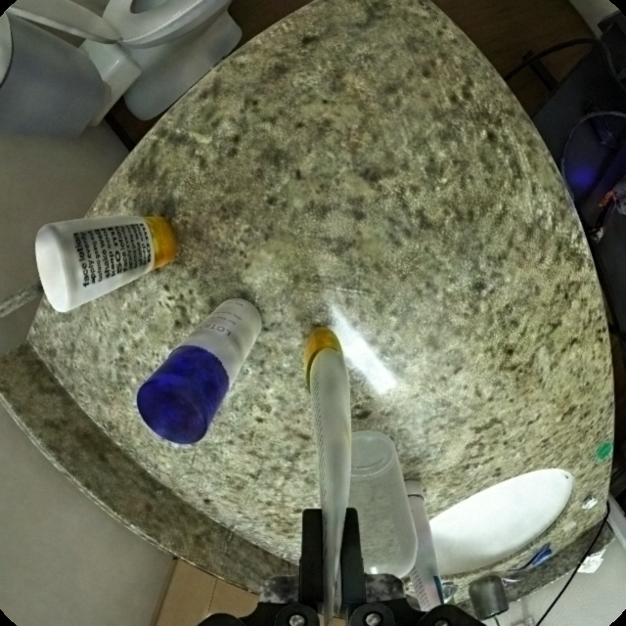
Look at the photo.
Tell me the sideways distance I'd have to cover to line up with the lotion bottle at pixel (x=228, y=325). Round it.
Left by 6 centimetres.

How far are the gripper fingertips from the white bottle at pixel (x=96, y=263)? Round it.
Around 15 centimetres.

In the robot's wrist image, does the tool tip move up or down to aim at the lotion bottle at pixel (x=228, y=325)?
Up.

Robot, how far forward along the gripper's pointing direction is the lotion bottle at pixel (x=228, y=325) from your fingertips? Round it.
Around 10 centimetres.

